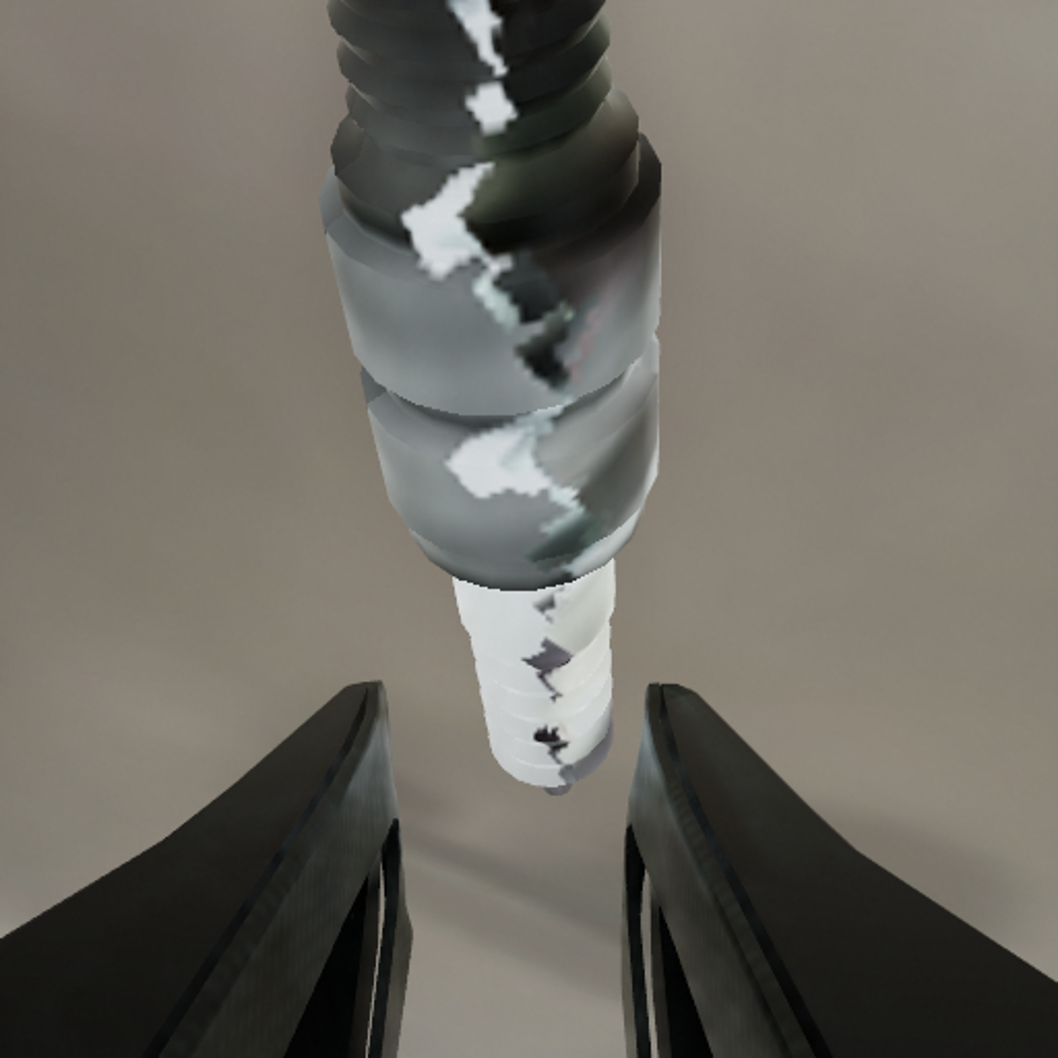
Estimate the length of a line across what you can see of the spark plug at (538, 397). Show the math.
Physical size ≈ 1.7 cm
Opposite edges: (366, 397), (659, 397)
Size in the image = 659 - 366 = 293 px
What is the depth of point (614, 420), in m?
0.07
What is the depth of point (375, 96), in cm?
5.5
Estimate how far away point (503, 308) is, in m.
0.06
